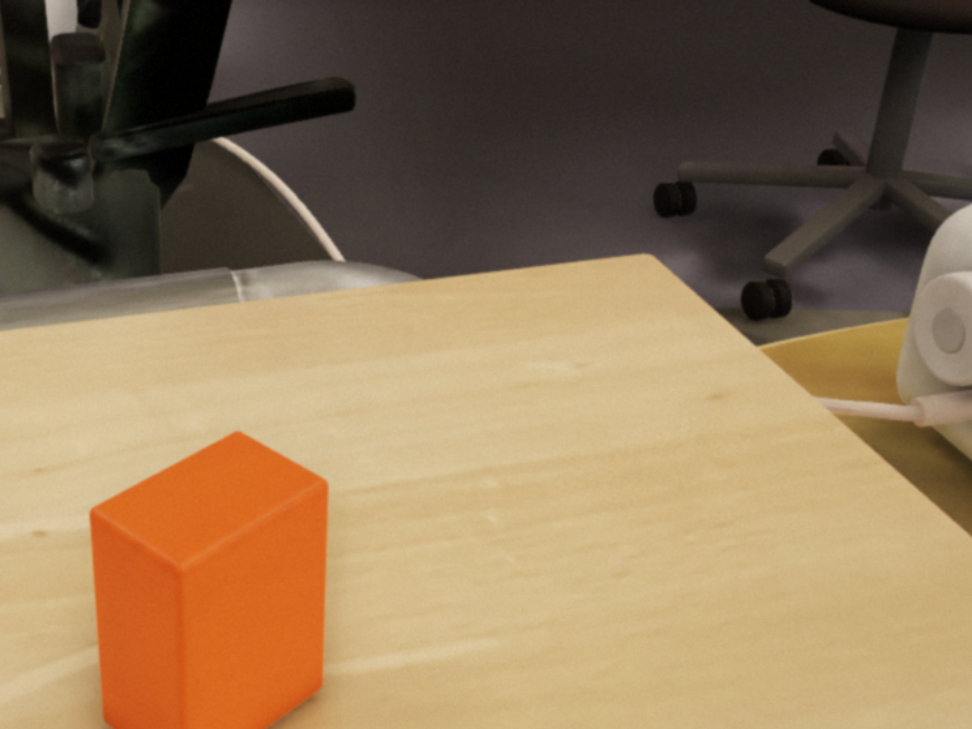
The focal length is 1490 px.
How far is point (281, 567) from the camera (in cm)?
19.7
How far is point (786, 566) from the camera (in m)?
0.245
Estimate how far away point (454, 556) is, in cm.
24.5
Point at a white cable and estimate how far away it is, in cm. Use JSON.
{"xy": [954, 402], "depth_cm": 44.9}
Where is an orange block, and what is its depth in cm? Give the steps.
Pixel: (247, 530)
Endpoints: (94, 591), (326, 591)
Size in the image = 326 - 94 = 232 px
True size ≈ 3.2 cm
Depth = focal length × true size / size in the image = 1490 × 3.2 / 232 = 20.6 cm
